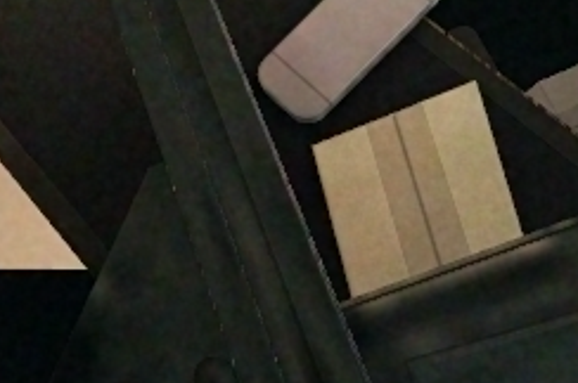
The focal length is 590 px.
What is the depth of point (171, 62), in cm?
12.2
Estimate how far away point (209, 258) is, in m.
0.105
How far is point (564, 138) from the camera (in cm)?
26.0
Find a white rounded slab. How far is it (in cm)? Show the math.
Location: (370, 10)
Endpoints: (322, 1), (380, 59)
Size in pixels = √((380 - 322)² + (59 - 1)²) = 82 px
True size ≈ 4.0 cm
Distance from the camera = focal length × true size / size in pixels = 590 × 4.0 / 82 = 28.8 cm
